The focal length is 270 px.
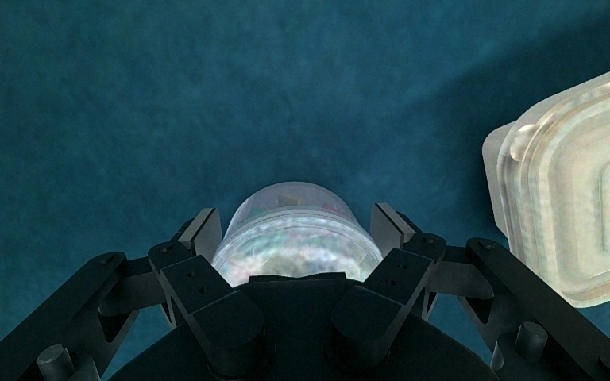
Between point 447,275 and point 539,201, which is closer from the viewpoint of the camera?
point 447,275

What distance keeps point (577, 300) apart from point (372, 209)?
13.2 cm

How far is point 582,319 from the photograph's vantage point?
6.6cm

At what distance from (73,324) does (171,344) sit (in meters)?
0.030

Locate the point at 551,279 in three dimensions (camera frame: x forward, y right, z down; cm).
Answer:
(14.9, 13.4, 4.9)

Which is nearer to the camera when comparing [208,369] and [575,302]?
[208,369]

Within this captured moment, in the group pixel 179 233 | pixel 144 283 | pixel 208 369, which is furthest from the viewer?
pixel 179 233

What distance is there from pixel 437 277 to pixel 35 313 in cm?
12.4

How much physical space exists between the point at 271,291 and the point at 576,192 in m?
0.158

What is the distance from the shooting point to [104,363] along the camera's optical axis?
3.21 inches

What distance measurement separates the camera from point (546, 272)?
5.85 inches

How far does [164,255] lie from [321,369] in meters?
0.069

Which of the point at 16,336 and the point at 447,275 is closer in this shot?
the point at 16,336

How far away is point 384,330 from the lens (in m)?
0.055

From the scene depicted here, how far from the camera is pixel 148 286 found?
0.320 ft

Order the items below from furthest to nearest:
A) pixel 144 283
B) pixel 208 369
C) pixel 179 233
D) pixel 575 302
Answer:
pixel 575 302 > pixel 179 233 > pixel 144 283 > pixel 208 369

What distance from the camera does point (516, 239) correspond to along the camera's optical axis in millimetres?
156

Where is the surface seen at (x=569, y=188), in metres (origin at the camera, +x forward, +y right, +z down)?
(0.136, 0.131, -0.001)

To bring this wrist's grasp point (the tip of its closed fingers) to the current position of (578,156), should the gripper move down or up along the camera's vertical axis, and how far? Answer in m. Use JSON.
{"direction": "up", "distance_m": 0.031}

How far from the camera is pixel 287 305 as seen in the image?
7.4 centimetres

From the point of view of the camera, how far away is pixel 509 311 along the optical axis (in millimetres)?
76

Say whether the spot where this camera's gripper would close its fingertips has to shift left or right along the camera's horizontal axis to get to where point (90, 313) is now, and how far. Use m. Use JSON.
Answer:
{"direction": "left", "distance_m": 0.056}

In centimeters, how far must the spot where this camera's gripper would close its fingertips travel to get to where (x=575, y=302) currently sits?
16.6

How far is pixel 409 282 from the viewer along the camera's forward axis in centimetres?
7.3

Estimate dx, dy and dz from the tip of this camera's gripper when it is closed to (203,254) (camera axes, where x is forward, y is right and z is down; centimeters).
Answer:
(-3.3, -4.0, 1.3)

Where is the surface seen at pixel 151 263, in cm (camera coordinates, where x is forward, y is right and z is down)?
(9.6, -5.4, 2.6)

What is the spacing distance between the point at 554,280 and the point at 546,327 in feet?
0.386
